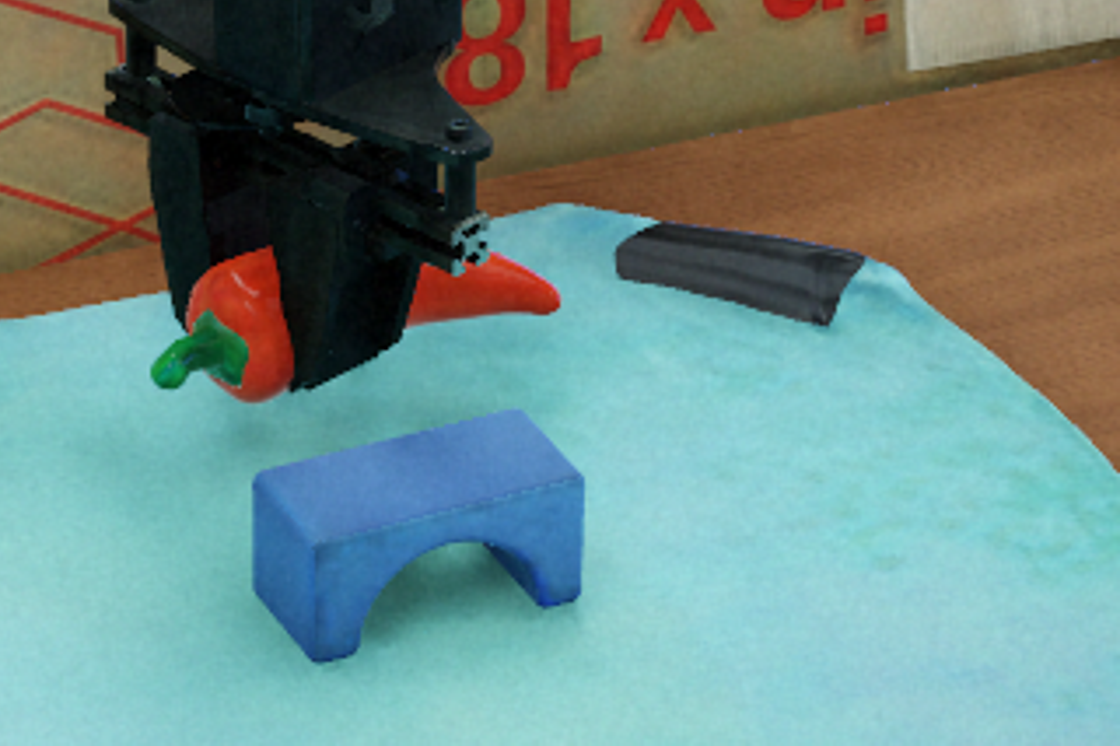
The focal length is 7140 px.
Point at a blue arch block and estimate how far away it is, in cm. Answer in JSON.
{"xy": [379, 488], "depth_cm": 138.9}
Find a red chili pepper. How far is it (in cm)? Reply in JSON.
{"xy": [250, 309], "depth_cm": 142.8}
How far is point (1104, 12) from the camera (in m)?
1.608
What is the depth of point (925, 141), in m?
1.578
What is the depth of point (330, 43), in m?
1.409
